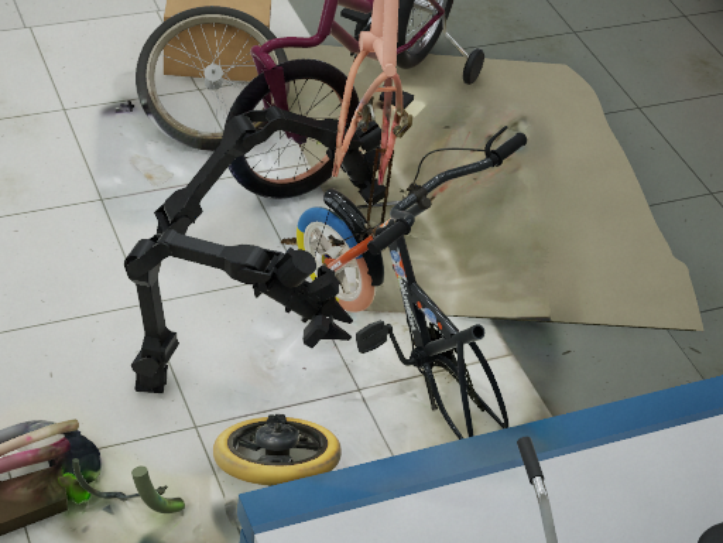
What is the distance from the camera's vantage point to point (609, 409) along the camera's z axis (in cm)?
326.4

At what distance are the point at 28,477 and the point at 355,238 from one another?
89.0cm

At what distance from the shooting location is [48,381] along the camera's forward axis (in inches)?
131.09

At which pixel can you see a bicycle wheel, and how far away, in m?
(151, 105), 3.986 m

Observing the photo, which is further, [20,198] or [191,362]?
[20,198]

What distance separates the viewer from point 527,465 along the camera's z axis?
2.330m

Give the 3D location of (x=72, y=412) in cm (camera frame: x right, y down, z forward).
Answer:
(-63.2, 30.8, 327.0)

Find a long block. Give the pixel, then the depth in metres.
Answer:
(21, 509), 3.012 metres

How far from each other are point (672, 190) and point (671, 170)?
0.289 feet

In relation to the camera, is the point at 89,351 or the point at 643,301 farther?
the point at 643,301

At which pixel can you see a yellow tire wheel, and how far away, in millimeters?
[283, 429], 3155 millimeters

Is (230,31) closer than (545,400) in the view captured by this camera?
No

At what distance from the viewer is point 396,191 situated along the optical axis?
393.0cm

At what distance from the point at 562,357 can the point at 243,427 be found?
0.818 m

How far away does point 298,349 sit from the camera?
3480 mm

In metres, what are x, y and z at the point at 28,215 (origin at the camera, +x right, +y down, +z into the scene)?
(-0.831, -0.139, 3.730)

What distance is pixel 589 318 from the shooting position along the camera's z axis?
3.658 metres

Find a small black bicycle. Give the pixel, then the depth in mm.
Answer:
(372, 245), 2947 mm

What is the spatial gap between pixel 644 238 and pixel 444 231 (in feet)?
1.750

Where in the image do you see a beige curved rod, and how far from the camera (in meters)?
(21,443), 3.060 meters

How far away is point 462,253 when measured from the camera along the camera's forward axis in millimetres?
3782

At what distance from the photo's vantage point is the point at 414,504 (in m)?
3.010
